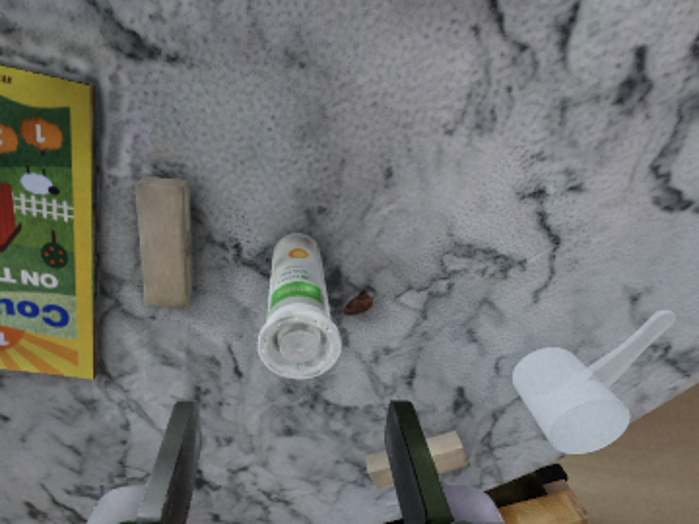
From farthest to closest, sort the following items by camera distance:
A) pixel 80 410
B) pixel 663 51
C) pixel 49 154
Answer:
pixel 80 410, pixel 663 51, pixel 49 154

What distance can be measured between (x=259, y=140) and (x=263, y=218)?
0.044 m

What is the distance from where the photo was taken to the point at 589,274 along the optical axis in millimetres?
268

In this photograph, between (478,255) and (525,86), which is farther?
(478,255)

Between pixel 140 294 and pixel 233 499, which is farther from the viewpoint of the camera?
pixel 233 499

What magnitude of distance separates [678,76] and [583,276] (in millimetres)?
113

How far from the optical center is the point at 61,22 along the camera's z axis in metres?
0.161

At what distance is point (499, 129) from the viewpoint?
216 millimetres

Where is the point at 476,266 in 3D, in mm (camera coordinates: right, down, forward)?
(75, 3, 255)

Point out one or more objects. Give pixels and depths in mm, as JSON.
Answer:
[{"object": "cup", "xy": [552, 391], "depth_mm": 264}, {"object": "white medicine bottle", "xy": [298, 255], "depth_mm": 201}]

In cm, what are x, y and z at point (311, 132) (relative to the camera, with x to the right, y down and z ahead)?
(-2.1, -6.7, 20.2)

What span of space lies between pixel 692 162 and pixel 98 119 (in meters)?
0.315

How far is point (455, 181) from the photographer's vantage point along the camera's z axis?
22.6 centimetres

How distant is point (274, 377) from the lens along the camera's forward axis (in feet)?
0.909

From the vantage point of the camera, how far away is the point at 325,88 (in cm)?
19.3

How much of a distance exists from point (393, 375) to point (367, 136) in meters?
0.169

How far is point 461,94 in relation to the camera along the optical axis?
0.672 feet

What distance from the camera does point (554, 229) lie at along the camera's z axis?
0.250 metres
